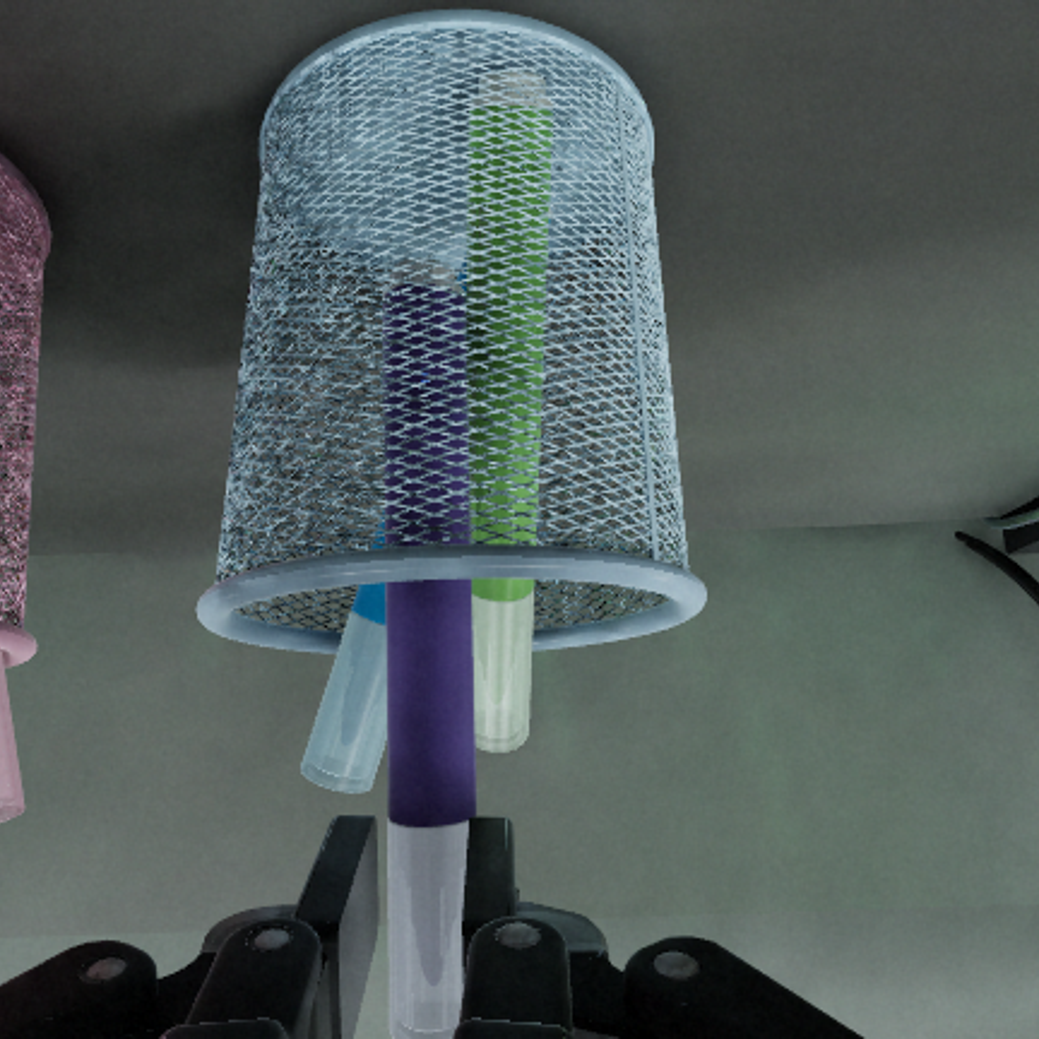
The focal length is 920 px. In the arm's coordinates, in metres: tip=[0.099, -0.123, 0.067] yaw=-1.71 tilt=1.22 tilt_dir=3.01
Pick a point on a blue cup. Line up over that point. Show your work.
Blue cup: pixel (366, 188)
Where the gripper would land: (429, 814)
Error right in the image ≈ -0.011 m
Error up in the image ≈ -0.005 m (measured parallel to the ground, though from here the point appears above the landing spot)
Image right, in the arm's axes = (cos(yaw), sin(yaw)) = (cos(-1.71), sin(-1.71)) = (-0.139, -0.990)
Image up, in the arm's axes = (-sin(yaw), cos(yaw)) = (0.990, -0.139)
Move = error right · image right + error up · image up = -0.011 · (-0.139, -0.990) + (-0.005) · (0.990, -0.139) = (-0.003, 0.012) m
New position = tip + move = (0.099, -0.123) + (-0.003, 0.012) = (0.096, -0.111) m
Length of the move = √((-0.003)² + 0.012²) = 0.012 m
Lined up before the move (within 0.02 m)? 0.012 < 0.02, so yes
